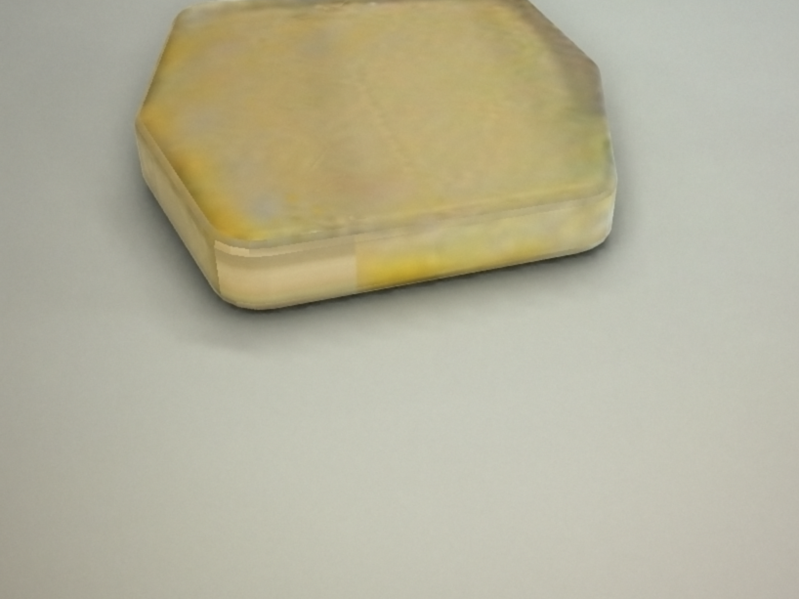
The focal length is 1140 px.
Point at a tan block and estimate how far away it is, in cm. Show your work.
Pixel: (491, 119)
Edges: (141, 170), (604, 96)
Apparent span = √((604 - 141)² + (170 - 96)²) = 469 px
True span ≈ 6.7 cm
Depth = focal length · true span / apparent span = 1140 · 6.7 / 469 = 16.3 cm
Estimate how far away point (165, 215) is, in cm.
16.0
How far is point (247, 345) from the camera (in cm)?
13.9
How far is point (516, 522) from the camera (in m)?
0.120
